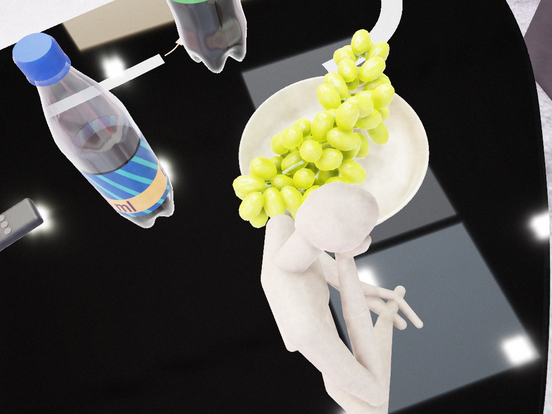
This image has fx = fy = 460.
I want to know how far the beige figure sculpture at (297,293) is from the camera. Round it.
roughly 0.27 m
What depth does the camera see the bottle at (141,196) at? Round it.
roughly 0.44 m
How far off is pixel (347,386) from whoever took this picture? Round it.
roughly 0.28 m
